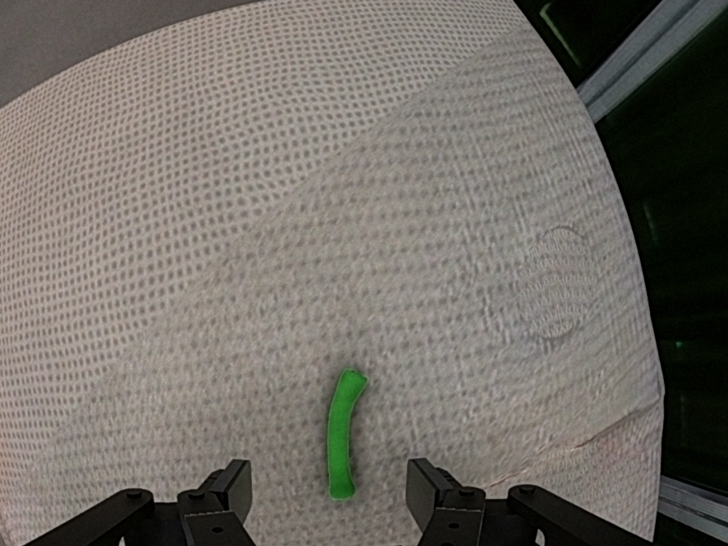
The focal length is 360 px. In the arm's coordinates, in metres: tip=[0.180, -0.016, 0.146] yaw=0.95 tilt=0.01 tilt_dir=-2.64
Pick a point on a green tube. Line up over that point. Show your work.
Green tube: at (344, 485)
Spot straight below the gripper: (327, 437)
Offset right in the picture ≈ 0.009 m
Offset up in the picture ≈ -0.027 m
Picture right, in the arm's axes = (cos(yaw), sin(yaw)) = (cos(0.95), sin(0.95)) = (0.582, 0.813)
Picture up, in the arm's axes = (-sin(yaw), cos(yaw)) = (-0.813, 0.582)
Move = offset right × picture right + offset up × picture up = 0.009 × (0.582, 0.813) + (-0.027) × (-0.813, 0.582) = (0.027, -0.008) m
Goal = tip + move = (0.180, -0.016) + (0.027, -0.008) = (0.207, -0.024) m
Distance to move = √(0.027² + (-0.008)²) = 0.028 m
Lined up to begin with (within 0.02 m)? 0.028 ≥ 0.02, so no
